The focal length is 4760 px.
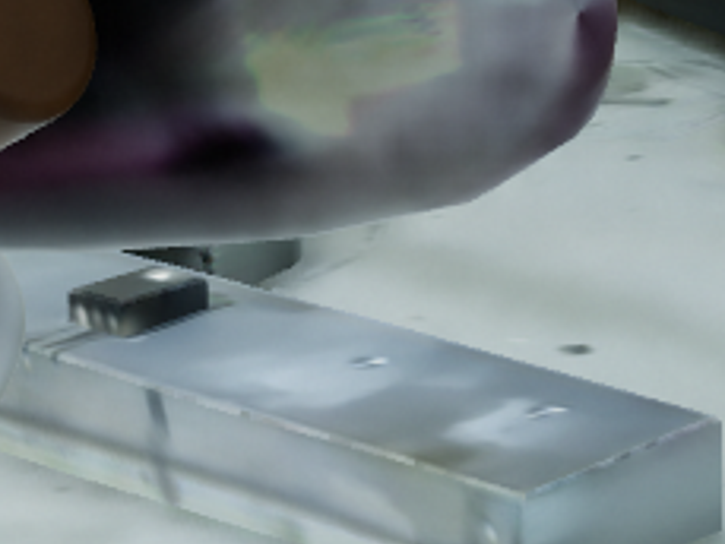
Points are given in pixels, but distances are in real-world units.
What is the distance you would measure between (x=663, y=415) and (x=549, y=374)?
1.9 centimetres

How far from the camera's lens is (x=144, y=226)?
0.339 metres

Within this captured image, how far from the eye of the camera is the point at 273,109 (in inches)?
12.75

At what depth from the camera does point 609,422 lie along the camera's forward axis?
54.9 cm

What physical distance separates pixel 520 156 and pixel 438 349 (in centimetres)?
24.9

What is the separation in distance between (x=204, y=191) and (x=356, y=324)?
0.252 meters

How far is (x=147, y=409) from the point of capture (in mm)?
565

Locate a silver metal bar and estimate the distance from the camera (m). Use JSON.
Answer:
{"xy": [87, 384], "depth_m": 0.571}

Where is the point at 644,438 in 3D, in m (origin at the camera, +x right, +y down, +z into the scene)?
(0.032, 0.019, 0.544)

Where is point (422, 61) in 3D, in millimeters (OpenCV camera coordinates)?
(4, -14, 319)

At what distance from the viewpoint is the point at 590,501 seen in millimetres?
536

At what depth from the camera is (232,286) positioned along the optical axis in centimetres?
59.7

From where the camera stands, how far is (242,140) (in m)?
0.326

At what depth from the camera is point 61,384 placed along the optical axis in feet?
1.883
